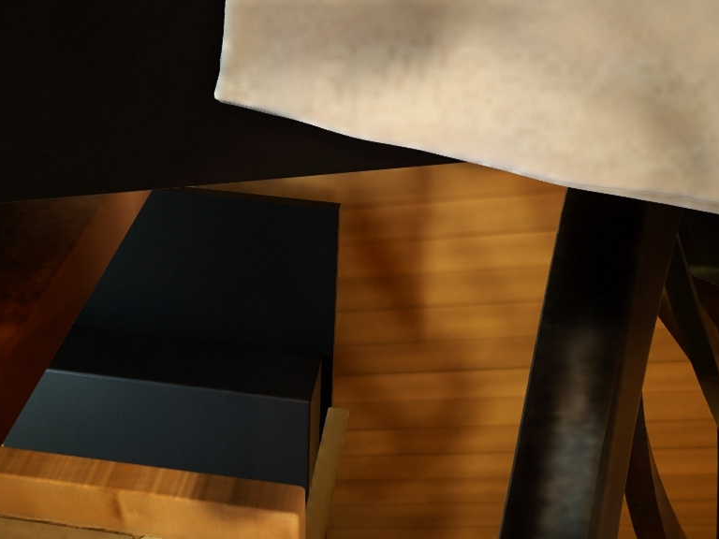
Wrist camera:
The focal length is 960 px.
[request] the depth at point (416,55)? I need it in m.
[reply] 0.30
[request] What's the additional depth of point (371,308) compared with point (621,330)? I need it in m.
[reply] 0.99
[request] Say which is more distant from the camera: point (413,410) or point (580,204).
[reply] point (413,410)
